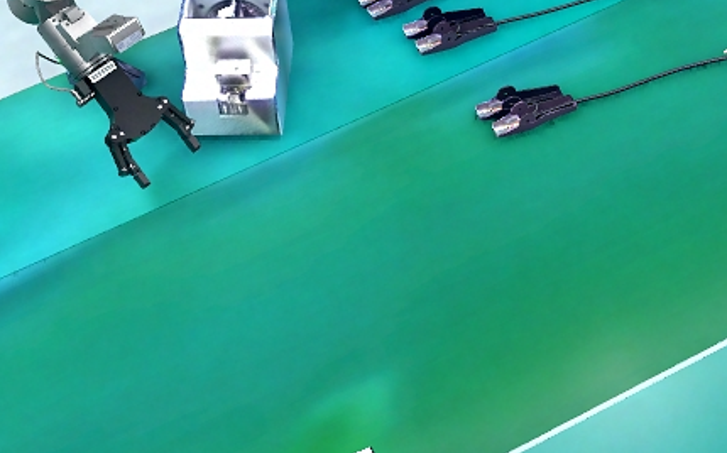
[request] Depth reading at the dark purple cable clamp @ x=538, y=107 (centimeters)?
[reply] 176 cm
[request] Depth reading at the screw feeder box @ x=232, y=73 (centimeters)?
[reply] 171 cm
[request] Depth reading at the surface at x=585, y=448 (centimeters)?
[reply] 147 cm
